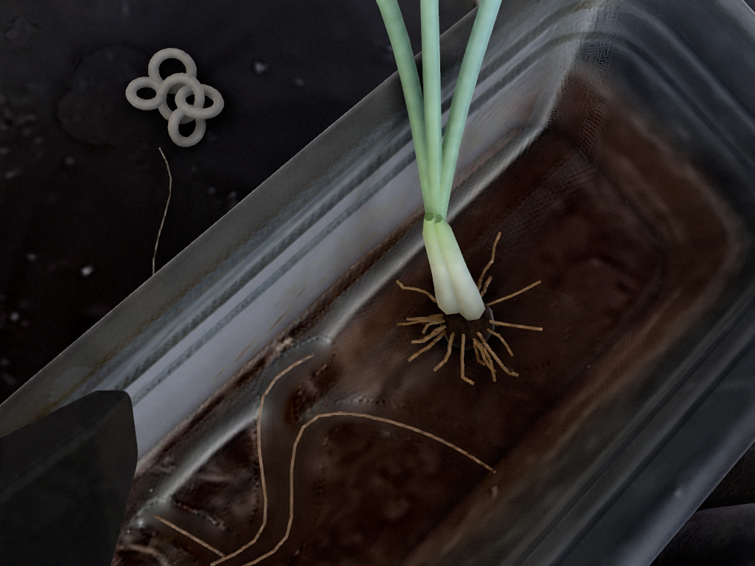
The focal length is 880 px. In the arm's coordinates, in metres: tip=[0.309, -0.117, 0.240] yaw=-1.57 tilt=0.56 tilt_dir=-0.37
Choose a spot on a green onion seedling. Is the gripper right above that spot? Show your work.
Green onion seedling: pixel (464, 306)
Spot straight below the gripper: (288, 421)
Error right in the picture ~ 0.054 m
Error up in the picture ~ 0.037 m
Picture right, in the arm's axes = (cos(yaw), sin(yaw)) = (cos(-1.57), sin(-1.57)) = (0.001, -1.000)
Picture up, in the arm's axes = (-sin(yaw), cos(yaw)) = (1.000, 0.001)
Move = error right * picture right + error up * picture up = 0.054 * (0.001, -1.000) + 0.037 * (1.000, 0.001) = (0.037, -0.054) m
Target = tip + move = (0.309, -0.117) + (0.037, -0.054) = (0.346, -0.171) m
Length of the move = sqrt(0.037**2 + (-0.054)**2) = 0.065 m
Lined up (within 0.02 m)? 0.065 >= 0.02, so no
